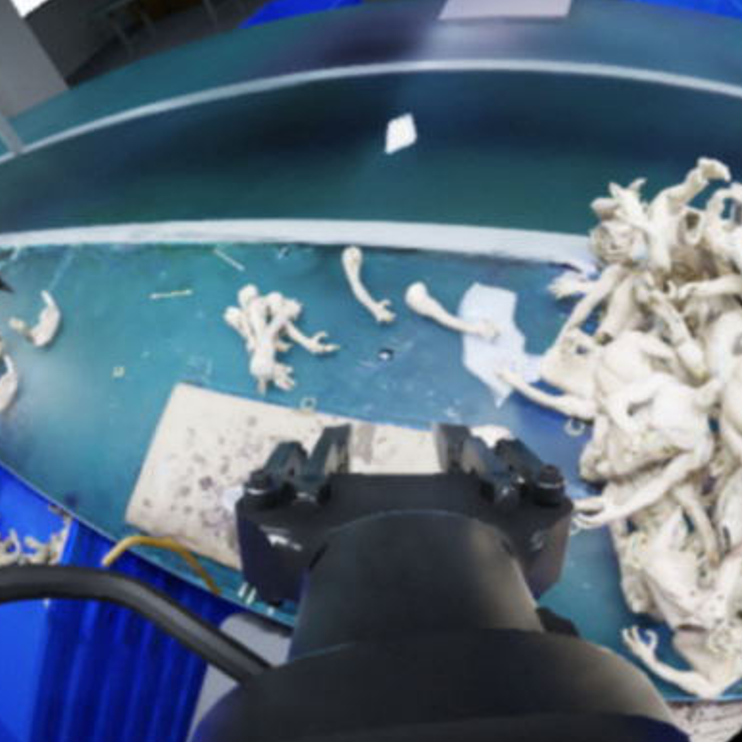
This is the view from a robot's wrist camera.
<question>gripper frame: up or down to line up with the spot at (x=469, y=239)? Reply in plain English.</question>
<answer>It's up.</answer>
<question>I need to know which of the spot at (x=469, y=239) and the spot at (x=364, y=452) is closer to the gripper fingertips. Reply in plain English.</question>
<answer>It would be the spot at (x=364, y=452).</answer>
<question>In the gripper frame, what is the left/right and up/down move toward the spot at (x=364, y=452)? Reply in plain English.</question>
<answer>Go 20 mm left and 68 mm down.</answer>
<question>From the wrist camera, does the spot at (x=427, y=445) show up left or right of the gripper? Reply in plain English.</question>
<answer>The answer is right.</answer>
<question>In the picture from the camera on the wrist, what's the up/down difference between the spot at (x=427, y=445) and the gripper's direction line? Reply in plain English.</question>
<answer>Target offset 59 mm down.</answer>
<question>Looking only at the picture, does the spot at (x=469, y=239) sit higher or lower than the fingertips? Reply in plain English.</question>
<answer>The spot at (x=469, y=239) is higher in the picture.</answer>
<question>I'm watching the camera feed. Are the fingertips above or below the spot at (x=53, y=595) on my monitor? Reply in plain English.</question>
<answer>The fingertips appear above the spot at (x=53, y=595) in the frame.</answer>
